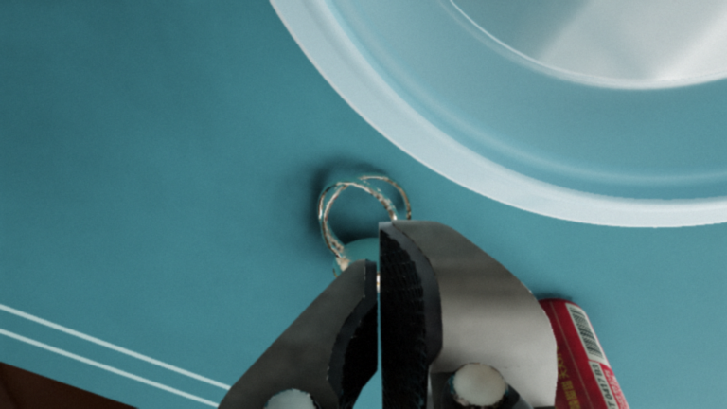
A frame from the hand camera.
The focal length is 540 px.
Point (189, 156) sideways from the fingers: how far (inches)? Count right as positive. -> -2.4
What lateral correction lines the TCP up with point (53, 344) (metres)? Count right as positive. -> -0.139
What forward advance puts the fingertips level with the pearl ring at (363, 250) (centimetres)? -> 4.9
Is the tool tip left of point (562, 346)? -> Yes
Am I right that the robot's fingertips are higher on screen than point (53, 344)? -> Yes
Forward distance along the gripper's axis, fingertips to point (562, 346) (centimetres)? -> 3.3
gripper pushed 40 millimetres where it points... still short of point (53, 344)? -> Yes
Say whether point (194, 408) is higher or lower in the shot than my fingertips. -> Lower
